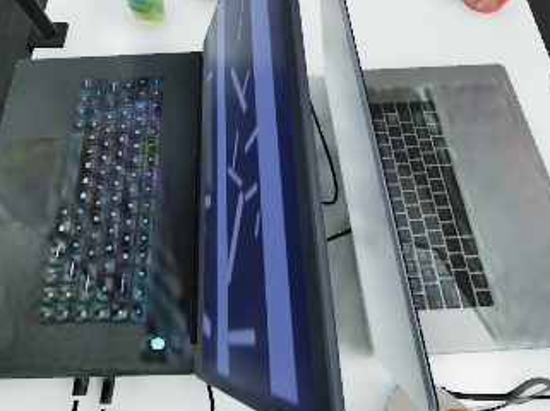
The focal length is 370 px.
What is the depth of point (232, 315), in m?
0.261
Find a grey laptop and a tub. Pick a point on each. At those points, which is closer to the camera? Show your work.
Grey laptop: at (418, 148), depth ≈ 46.9 cm
Tub: at (141, 9), depth ≈ 52.4 cm
Compare the depths: 46.9 < 52.4
Closer to the camera: grey laptop
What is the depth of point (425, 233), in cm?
42.7
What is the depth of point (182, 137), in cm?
45.9
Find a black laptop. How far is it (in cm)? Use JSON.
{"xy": [173, 213], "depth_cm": 42.1}
